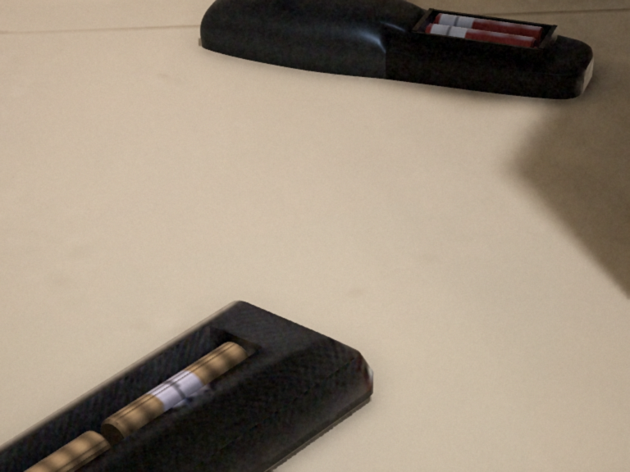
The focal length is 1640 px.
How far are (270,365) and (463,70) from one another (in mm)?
228

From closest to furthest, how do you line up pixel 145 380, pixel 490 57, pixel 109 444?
pixel 109 444 → pixel 145 380 → pixel 490 57

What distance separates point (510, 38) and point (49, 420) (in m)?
0.288

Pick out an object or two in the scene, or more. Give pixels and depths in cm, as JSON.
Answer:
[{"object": "black battery compartment casing", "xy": [536, 61], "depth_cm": 63.2}]

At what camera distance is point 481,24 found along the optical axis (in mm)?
650

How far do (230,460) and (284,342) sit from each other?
0.046 meters

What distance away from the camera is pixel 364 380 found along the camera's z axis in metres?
0.453

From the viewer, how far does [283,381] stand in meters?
0.437

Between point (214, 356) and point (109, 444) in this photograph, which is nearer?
point (109, 444)

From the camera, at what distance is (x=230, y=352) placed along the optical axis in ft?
1.473

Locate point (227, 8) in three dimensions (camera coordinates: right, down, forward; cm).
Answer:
(-3.6, -9.3, 66.8)

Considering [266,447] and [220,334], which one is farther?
[220,334]

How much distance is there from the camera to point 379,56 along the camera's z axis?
0.642 m

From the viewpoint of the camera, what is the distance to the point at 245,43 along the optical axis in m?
0.660

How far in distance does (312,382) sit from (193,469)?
0.047 meters

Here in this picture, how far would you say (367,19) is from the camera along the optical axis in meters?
0.647

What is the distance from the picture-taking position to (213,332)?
459mm

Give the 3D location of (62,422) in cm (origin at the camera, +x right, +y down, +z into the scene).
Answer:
(-6.5, 4.8, 42.3)
